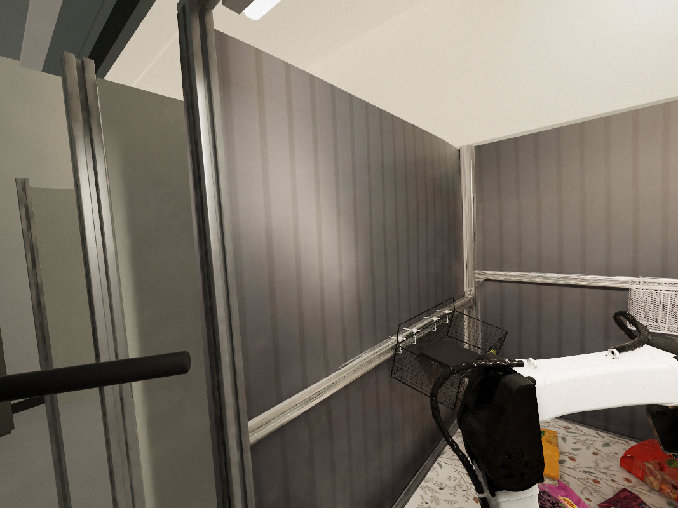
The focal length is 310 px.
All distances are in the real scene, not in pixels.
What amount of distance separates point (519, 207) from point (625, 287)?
36.6 centimetres

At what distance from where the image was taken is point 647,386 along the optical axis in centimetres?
36.3

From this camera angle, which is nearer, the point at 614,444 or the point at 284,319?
the point at 284,319

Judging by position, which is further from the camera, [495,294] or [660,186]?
[495,294]

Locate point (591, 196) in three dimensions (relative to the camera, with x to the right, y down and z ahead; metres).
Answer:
(0.752, -0.172, 0.946)

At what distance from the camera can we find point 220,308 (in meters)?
0.375

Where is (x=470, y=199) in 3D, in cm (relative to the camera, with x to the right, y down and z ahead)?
(46.9, -19.5, 112.0)

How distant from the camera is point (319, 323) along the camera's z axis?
556 mm

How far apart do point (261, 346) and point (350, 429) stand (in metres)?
0.316

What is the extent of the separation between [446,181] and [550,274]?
440 mm

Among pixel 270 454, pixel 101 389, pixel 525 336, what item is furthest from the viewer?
pixel 525 336

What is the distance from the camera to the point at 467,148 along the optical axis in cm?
111.0

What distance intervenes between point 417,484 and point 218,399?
0.675m

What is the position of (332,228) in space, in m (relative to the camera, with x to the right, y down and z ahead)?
(-0.014, -0.049, 0.582)

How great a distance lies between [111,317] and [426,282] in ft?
2.487

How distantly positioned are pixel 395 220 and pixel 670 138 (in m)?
0.754

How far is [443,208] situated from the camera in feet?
3.256

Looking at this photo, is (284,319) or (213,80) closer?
(213,80)

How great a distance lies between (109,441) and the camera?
1.688 feet

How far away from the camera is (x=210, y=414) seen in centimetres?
39.5

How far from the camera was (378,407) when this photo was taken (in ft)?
2.354

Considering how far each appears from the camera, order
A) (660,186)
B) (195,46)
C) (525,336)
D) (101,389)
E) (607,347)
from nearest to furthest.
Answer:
(195,46) → (101,389) → (660,186) → (607,347) → (525,336)

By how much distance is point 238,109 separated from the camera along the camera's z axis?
0.424m
